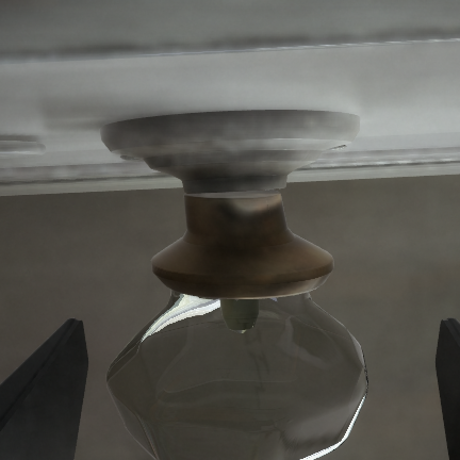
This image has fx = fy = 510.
The spot at 3,149 is positioned to the gripper's left.
The fingertips would come level with the spot at 3,149 after a forward move of 0.007 m.
Pointing the TCP at the spot at 3,149 means moving it in the image up.
